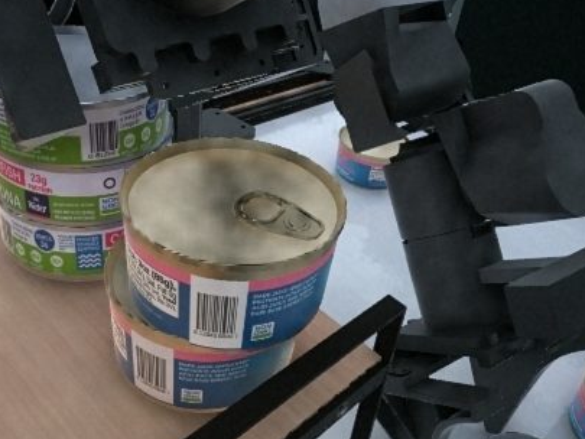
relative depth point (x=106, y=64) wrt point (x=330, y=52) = -184 mm
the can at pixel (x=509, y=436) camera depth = 399 mm
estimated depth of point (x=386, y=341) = 283 mm
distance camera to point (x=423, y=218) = 350 mm
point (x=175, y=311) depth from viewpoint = 215 mm
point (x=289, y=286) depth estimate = 212 mm
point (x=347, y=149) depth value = 668 mm
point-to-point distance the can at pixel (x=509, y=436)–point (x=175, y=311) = 282 mm
